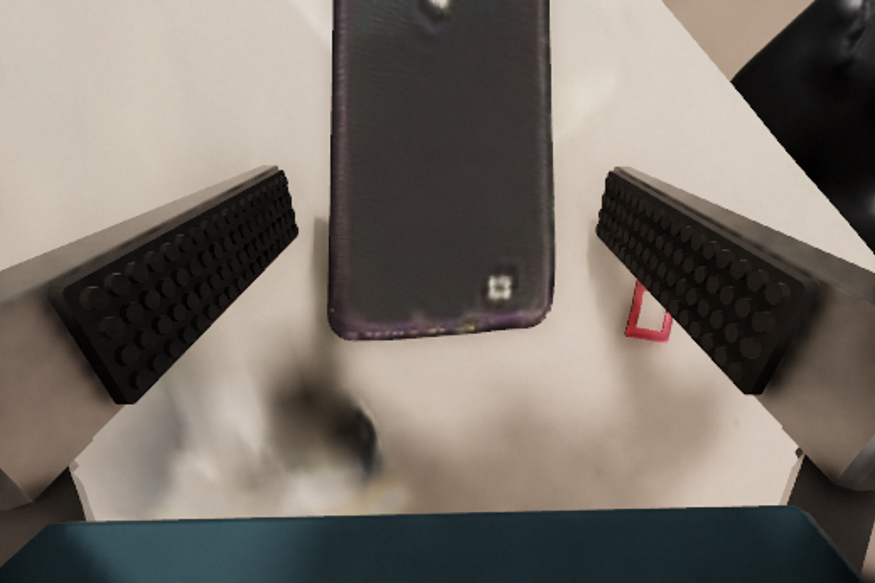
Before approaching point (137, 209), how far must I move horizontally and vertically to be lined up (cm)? left by 11.5, down by 0.9
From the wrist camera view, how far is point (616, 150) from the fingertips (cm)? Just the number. 6.8
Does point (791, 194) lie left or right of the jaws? right
